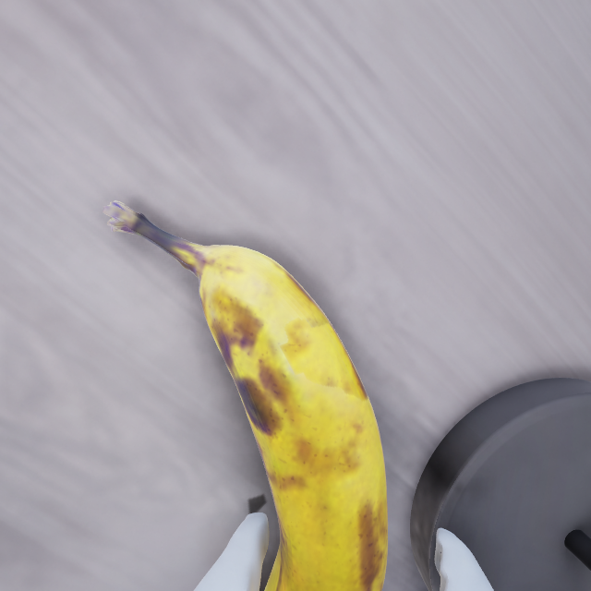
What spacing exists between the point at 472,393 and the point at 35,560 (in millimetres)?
172

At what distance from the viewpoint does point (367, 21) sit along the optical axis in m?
0.110

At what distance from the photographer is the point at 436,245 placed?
124mm

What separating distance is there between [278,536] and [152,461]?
0.057 metres

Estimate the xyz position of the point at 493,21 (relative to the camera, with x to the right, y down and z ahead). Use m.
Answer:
(0.067, -0.092, 0.115)

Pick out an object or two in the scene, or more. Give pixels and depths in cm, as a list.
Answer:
- yellow banana (311, 428): 8.9 cm

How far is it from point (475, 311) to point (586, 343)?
0.052 meters

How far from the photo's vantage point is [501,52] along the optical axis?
0.117 metres

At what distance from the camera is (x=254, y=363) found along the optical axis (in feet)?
0.295

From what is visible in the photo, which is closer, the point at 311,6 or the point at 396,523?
the point at 311,6

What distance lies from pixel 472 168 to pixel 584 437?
0.105 m

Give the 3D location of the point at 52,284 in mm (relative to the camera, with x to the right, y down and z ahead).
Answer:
(-78, -3, 109)

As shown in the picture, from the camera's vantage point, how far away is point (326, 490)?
0.093 metres

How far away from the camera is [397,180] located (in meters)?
0.119

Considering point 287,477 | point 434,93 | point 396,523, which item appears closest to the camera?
point 287,477

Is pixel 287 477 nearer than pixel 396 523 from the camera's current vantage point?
Yes

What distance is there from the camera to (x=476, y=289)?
0.422 ft

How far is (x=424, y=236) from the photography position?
123mm
